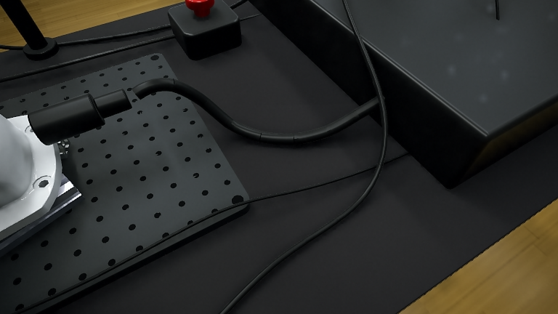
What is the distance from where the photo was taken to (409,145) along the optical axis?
377 millimetres

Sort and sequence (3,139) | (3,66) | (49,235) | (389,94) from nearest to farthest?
(3,139)
(49,235)
(389,94)
(3,66)

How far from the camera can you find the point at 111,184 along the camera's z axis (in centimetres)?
35.1

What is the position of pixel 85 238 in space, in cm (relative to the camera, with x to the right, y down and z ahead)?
(-18.5, 7.7, 31.4)

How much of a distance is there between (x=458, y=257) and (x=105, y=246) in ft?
1.090

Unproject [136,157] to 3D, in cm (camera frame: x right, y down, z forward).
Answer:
(-16.2, 0.0, 37.3)

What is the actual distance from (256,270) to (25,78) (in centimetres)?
44.8

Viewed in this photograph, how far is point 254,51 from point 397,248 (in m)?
0.353

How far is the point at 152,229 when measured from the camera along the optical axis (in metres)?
0.319

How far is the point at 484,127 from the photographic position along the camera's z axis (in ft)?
0.958

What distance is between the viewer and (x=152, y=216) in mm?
328

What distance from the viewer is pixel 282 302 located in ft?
0.949

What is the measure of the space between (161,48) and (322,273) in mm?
420

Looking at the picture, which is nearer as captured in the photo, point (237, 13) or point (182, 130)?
point (182, 130)

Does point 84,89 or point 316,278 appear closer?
point 316,278

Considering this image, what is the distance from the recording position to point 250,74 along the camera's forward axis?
1.574 ft

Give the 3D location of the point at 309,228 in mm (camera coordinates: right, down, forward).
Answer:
(30, 72, 331)

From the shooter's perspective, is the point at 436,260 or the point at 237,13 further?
the point at 237,13

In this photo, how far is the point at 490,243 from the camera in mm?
319

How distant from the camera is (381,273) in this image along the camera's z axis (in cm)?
30.3

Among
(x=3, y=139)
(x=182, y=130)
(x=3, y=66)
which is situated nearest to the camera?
(x=3, y=139)

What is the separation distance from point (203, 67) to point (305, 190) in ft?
0.868

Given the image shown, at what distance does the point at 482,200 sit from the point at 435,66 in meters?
0.150
